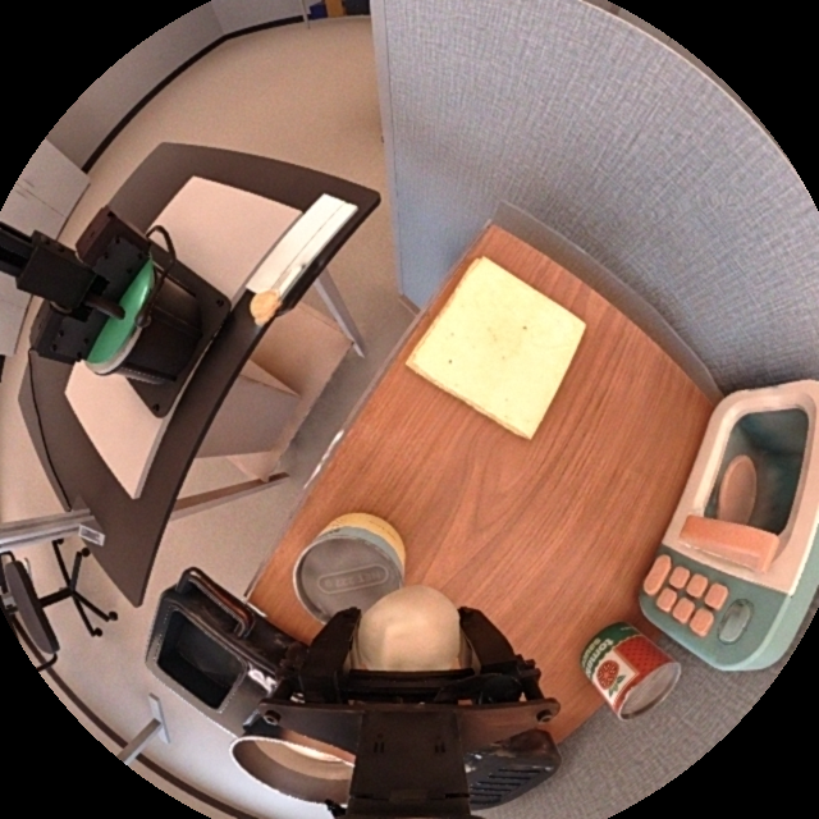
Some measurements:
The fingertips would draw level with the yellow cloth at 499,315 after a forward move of 3.0 inches.
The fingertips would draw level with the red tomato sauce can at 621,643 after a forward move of 2.1 inches.
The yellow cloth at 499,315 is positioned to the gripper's right.
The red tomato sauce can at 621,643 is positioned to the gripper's right.
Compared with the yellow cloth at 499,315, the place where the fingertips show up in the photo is lower.
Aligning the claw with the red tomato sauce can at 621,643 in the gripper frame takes 7.2 inches to the right and 3.6 inches down.
